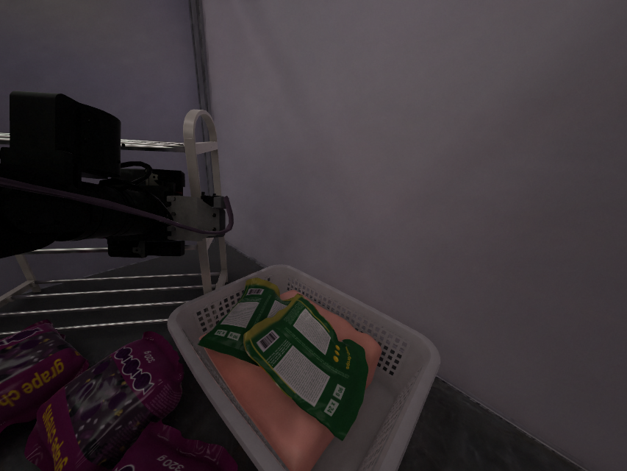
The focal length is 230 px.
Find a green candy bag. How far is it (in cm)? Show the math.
Pixel: (320, 379)
Endpoints: (286, 395), (337, 336)
Apparent span = √((337 - 286)² + (395 - 336)²) = 78 px
True span ≈ 10.0 cm
Depth = focal length × true span / apparent span = 230 × 10.0 / 78 = 29.5 cm
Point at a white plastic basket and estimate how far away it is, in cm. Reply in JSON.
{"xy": [381, 443], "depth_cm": 24.5}
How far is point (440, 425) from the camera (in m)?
0.327
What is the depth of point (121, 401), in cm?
27.2
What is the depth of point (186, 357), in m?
0.301
